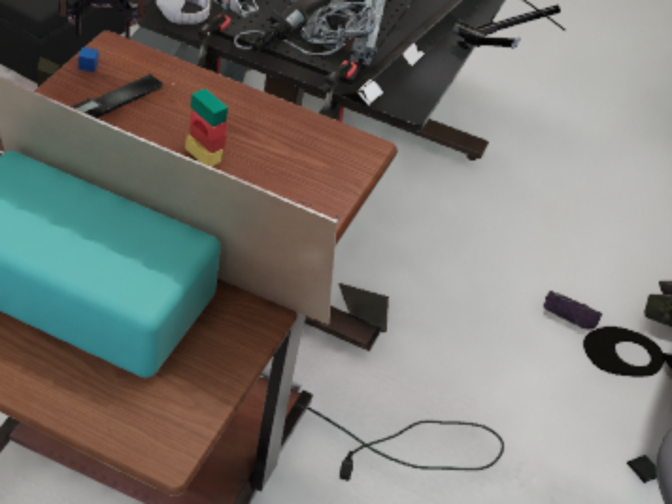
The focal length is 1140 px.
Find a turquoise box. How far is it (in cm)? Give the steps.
Pixel: (59, 233)
Edge pixels: (38, 328), (99, 186)
Apparent size = sqrt((99 - 38)^2 + (328 - 186)^2) = 155 px
Actual size: about 24.5 cm
Distance = focal length * actual size / apparent size = 1140 * 24.5 / 155 = 180.2 cm
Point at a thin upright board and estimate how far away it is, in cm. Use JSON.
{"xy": [267, 265], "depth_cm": 179.2}
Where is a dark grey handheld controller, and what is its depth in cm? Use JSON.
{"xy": [310, 12], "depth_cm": 220.9}
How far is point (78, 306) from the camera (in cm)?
168.2
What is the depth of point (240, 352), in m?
1.798
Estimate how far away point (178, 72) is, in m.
2.064
